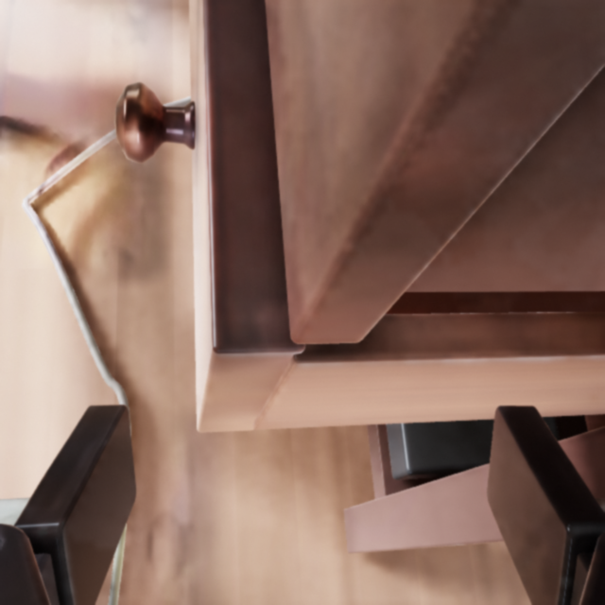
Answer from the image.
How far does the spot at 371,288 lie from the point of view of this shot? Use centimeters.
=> 11.5 centimetres.
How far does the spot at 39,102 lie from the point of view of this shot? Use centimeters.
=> 75.7 centimetres.
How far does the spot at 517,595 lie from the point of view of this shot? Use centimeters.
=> 66.4 centimetres.
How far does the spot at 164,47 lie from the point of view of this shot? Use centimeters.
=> 81.8 centimetres.
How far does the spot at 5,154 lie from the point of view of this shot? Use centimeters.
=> 72.6 centimetres.
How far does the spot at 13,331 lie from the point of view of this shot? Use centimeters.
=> 66.0 centimetres.
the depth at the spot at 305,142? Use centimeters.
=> Looks like 12.6 centimetres.
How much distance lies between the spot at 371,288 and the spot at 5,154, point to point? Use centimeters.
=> It comes to 71.2 centimetres.
